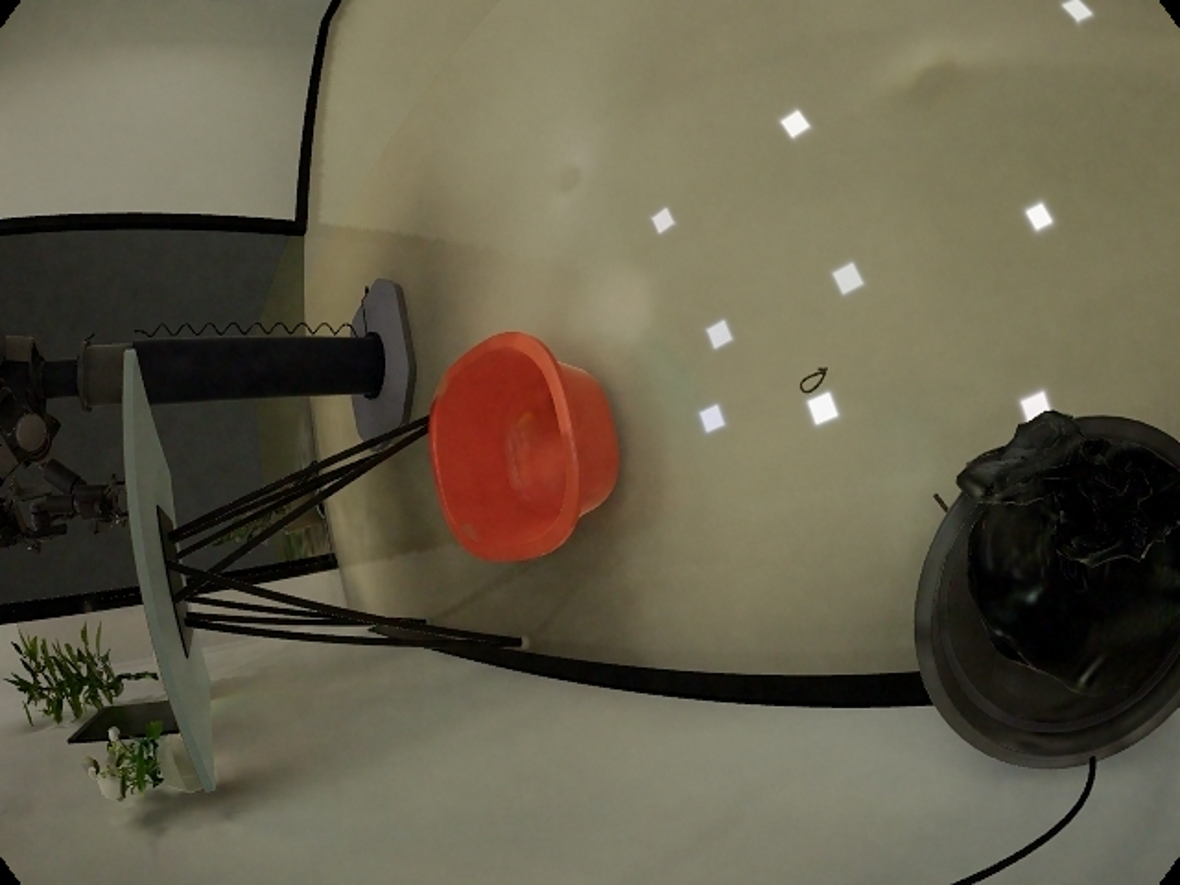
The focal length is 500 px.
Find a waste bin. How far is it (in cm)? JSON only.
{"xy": [1061, 613], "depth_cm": 23.6}
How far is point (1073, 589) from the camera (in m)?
0.229
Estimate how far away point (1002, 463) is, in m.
0.242
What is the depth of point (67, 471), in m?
0.908
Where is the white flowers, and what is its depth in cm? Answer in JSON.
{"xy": [183, 773], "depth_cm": 38.6}
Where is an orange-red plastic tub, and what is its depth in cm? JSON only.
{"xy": [554, 415], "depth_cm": 89.4}
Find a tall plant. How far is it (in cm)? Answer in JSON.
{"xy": [82, 681], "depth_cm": 62.8}
